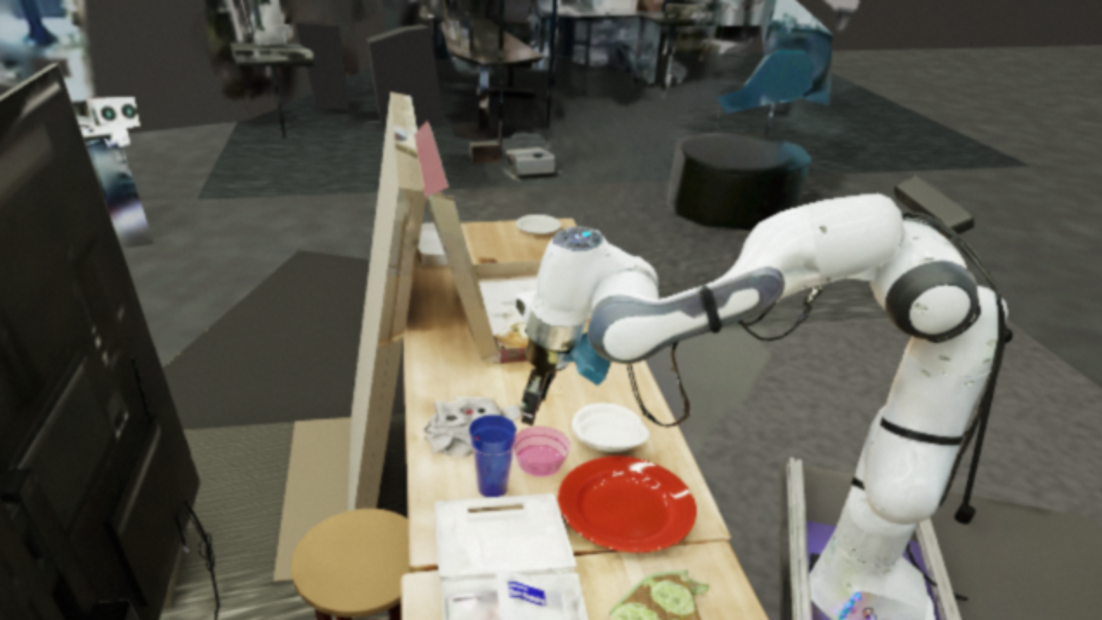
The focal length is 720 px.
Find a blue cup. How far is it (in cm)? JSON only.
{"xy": [489, 465], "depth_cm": 135.1}
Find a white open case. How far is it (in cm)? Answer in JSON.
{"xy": [492, 536], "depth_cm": 133.1}
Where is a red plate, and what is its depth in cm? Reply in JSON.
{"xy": [619, 494], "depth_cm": 141.8}
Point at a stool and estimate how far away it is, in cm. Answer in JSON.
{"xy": [338, 567], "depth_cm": 169.6}
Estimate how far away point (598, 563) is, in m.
1.285
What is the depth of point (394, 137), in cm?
199.6
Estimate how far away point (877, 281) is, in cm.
98.0
